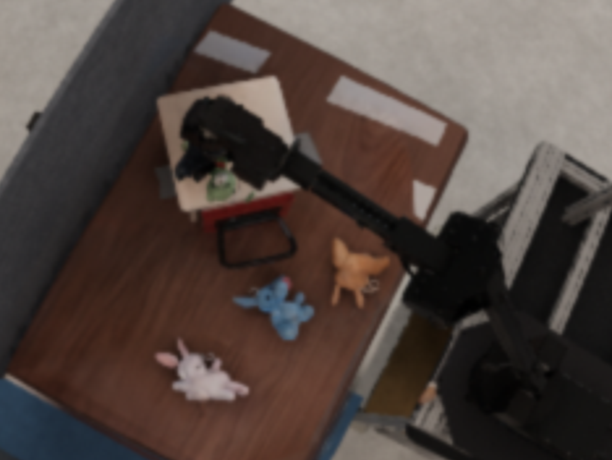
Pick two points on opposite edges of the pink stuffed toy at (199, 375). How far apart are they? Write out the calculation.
Actual span ≈ 10.7 cm
Edge pixels: (165, 353), (235, 399)
Span in pixels = √((235 - 165)² + (399 - 353)²) = 84 px
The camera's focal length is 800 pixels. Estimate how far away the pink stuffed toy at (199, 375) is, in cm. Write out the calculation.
Distance = focal length × actual span / span in pixels = 800 × 10.7 / 84 = 101.9 cm
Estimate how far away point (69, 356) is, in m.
1.016
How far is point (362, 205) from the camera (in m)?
0.736
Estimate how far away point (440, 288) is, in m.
0.701
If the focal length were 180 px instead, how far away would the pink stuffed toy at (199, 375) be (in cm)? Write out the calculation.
Distance = focal length × actual span / span in pixels = 180 × 10.7 / 84 = 22.9 cm
